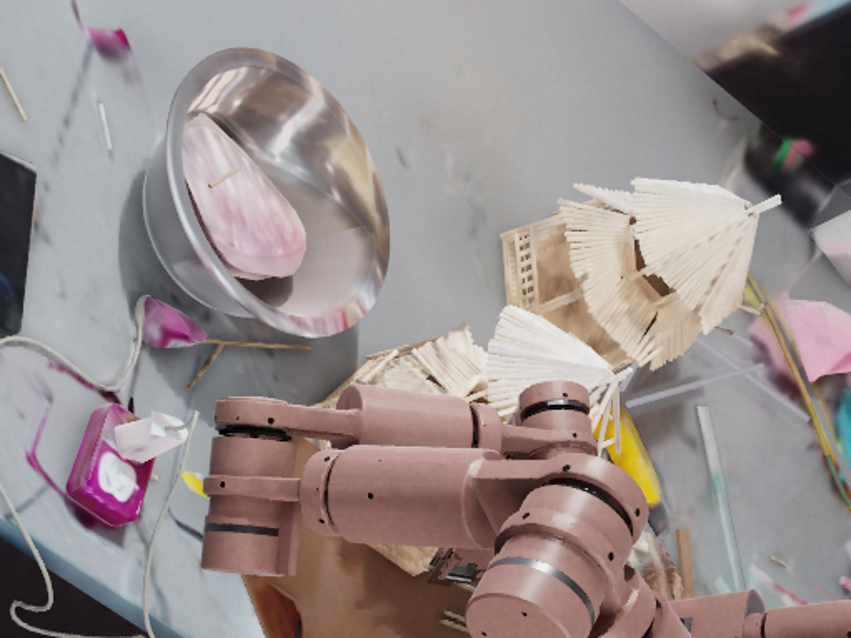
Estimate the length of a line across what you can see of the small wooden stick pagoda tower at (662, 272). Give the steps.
Actual size ≈ 24.2 cm
Edge pixels: (504, 279), (749, 269)
Size in pixels = sqrt((749 - 504)^2 + (279 - 269)^2) = 245 px
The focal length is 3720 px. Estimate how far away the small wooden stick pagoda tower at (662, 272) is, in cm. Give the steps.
Distance = focal length * actual size / size in pixels = 3720 * 24.2 / 245 = 367.4 cm
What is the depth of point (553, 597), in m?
2.555
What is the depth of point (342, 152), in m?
3.399
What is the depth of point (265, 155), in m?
3.417
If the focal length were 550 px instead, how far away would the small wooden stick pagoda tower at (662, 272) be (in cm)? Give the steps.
Distance = focal length * actual size / size in pixels = 550 * 24.2 / 245 = 54.3 cm
